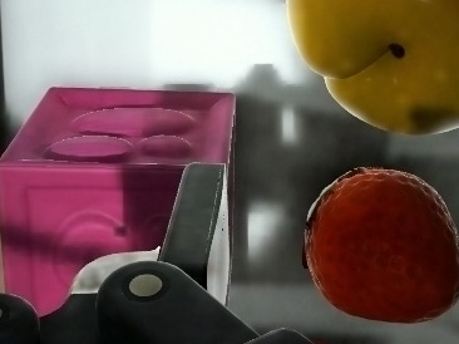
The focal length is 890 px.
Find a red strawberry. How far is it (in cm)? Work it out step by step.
Location: (386, 230)
Endpoints: (376, 319), (396, 170)
Apparent size = √((396 − 376)² + (319 − 170)²) = 150 px
Real size ≈ 4.0 cm
Depth = focal length × real size ÷ apparent size = 890 × 4.0 ÷ 150 = 23.7 cm
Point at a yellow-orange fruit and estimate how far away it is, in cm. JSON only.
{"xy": [440, 19], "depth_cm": 19.1}
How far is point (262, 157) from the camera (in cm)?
26.6
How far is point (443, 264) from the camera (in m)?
0.232
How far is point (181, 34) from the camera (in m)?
0.252
